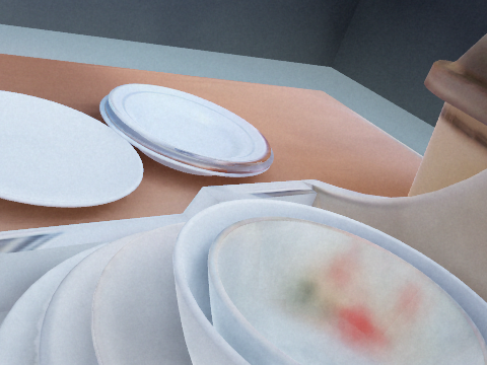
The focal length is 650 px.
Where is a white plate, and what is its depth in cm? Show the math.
Position in the image: (201, 138)
Edge pixels: (108, 95), (269, 156)
Apparent span = √((269 - 108)² + (156 - 95)²) = 172 px
Actual span ≈ 14.3 cm
Distance from the camera = focal length · actual span / apparent span = 650 · 14.3 / 172 = 54.0 cm
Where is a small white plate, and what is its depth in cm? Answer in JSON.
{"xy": [39, 171], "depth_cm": 44.1}
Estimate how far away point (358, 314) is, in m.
0.29
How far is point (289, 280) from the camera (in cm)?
29.6
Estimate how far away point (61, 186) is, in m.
0.43
